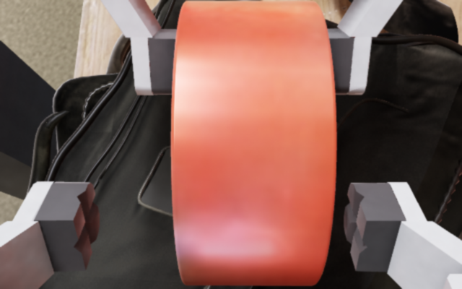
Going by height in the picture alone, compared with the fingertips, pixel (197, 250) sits lower.
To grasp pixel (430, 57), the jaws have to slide right.
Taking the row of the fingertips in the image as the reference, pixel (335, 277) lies below it.
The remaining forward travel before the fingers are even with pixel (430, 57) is 194 mm.
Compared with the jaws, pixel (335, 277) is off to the right.
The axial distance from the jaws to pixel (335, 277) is 72 mm.
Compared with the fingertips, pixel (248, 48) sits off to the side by 7 mm to the right.
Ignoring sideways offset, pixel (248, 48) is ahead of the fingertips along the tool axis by 11 mm.
